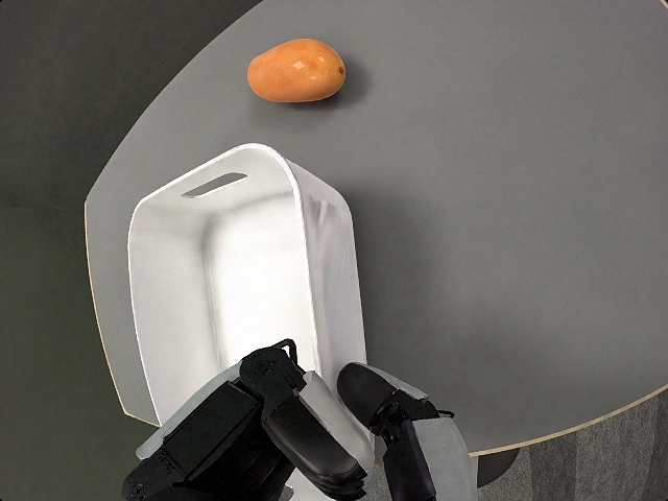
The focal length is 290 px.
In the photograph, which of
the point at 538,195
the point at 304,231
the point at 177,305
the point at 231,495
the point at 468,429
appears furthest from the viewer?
the point at 177,305

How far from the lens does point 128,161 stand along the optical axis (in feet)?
1.453

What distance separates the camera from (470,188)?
19.8 centimetres

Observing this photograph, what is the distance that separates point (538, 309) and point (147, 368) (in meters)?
0.346

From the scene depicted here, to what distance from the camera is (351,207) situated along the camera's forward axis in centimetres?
24.2

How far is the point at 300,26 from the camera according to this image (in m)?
0.266

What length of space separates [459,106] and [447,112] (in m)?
0.012

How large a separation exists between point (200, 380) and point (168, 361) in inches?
1.81

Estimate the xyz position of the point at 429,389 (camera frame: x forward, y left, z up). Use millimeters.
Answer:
(212, -80, -117)

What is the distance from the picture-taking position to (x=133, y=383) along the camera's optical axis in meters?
0.461

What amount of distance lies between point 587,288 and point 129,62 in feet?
2.791

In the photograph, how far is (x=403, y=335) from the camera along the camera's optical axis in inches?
8.77

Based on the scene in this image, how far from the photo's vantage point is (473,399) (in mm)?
195

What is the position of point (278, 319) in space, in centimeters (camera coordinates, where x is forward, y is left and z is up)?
(25.7, 5.2, -6.4)

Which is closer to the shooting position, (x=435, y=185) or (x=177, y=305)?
(x=435, y=185)

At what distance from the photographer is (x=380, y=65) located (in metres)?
0.227

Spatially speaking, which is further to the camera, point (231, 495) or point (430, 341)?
point (430, 341)
